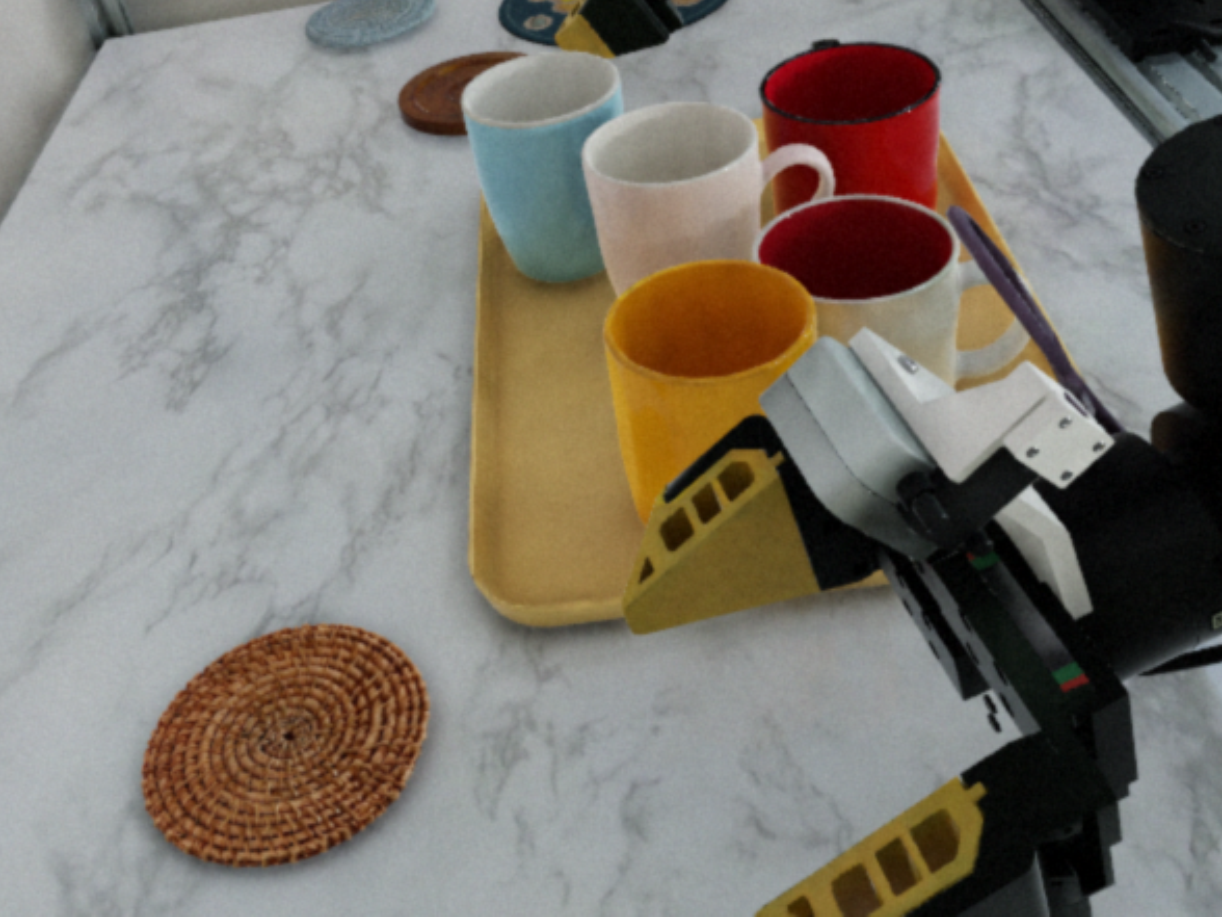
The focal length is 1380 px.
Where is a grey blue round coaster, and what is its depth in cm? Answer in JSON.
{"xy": [331, 23], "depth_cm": 110.4}
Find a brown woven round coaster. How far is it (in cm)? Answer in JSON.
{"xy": [323, 728], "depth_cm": 52.2}
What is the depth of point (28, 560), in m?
0.636
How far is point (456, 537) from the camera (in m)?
0.603
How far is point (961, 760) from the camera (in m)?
0.472
